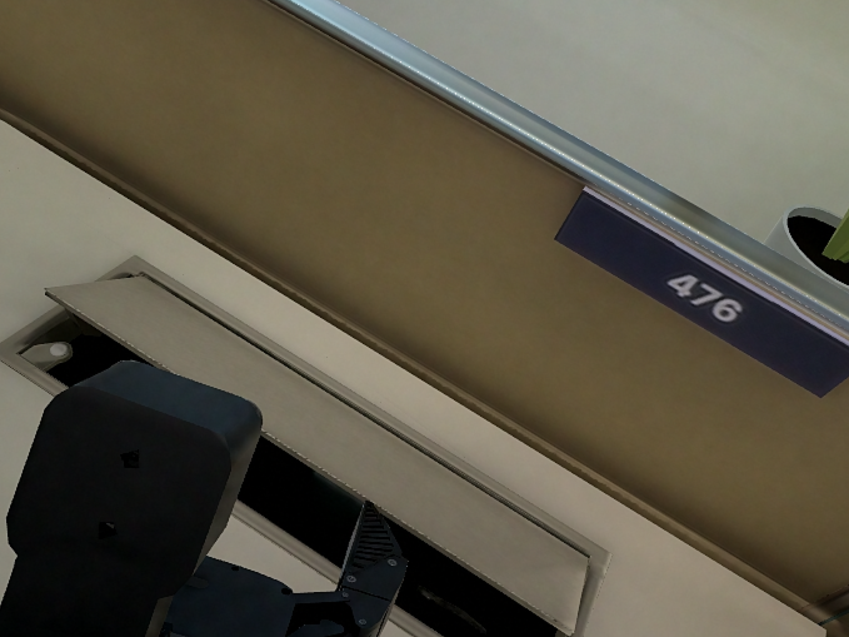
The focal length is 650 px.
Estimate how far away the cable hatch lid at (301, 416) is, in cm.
51.6
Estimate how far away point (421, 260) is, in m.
0.561
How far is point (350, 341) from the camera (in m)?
0.618
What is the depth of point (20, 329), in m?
0.524
